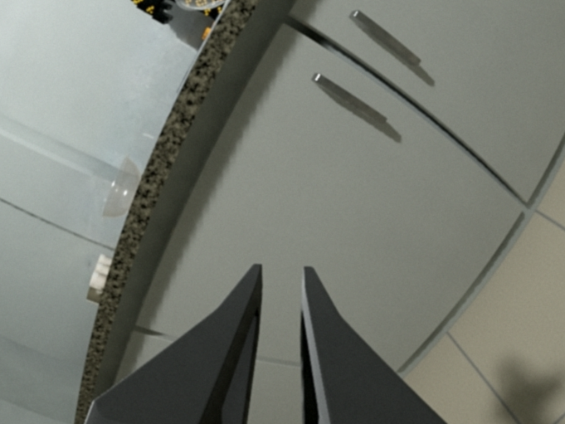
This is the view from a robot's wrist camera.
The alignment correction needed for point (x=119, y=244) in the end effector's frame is 23.8 centimetres left and 18.7 centimetres down.
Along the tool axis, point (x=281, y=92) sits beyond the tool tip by 34.0 centimetres.
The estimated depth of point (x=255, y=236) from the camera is 49.3 centimetres.
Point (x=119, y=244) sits 38.0 centimetres from the gripper's fingertips.
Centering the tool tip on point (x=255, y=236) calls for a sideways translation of 6.0 centimetres left.
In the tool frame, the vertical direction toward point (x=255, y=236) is down.
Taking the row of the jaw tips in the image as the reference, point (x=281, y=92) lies above it.
